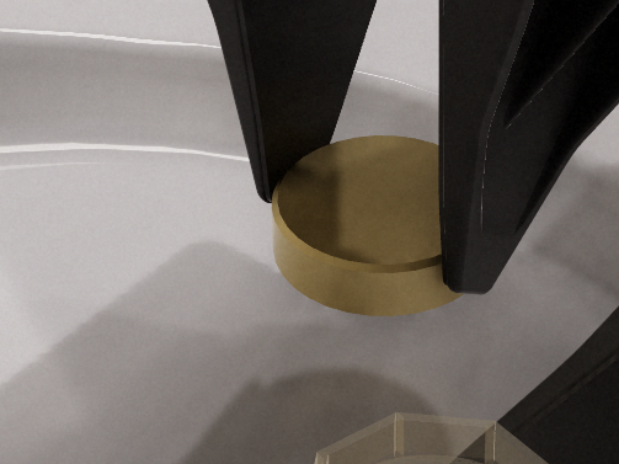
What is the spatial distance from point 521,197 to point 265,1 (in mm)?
51

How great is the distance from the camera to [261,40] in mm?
355

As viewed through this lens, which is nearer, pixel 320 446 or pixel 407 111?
pixel 320 446

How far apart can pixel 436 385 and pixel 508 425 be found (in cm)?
9.0

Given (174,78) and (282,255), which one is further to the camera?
(174,78)

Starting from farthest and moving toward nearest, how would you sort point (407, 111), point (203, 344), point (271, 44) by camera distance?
point (407, 111), point (203, 344), point (271, 44)

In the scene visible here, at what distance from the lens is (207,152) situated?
42.9 centimetres

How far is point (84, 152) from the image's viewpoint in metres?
0.429

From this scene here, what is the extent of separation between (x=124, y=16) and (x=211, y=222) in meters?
0.052

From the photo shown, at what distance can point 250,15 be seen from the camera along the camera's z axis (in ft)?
1.148

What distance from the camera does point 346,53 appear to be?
0.378 metres

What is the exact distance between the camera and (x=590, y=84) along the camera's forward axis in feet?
1.165

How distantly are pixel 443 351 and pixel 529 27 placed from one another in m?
0.075

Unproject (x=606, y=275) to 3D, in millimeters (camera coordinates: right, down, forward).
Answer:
(53, 8, 398)

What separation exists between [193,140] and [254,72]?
76 millimetres

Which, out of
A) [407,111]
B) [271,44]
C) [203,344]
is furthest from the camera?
[407,111]

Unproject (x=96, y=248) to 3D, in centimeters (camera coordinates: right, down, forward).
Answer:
(-3.9, 0.3, 40.7)

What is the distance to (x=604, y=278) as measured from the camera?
39.8 centimetres

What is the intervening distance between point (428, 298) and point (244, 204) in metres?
0.068

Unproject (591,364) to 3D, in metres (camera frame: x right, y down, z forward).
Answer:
(0.036, 0.017, 0.282)

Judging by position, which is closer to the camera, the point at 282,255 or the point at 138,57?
the point at 282,255

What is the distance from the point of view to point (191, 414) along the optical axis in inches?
14.69

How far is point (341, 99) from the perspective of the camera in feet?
1.251
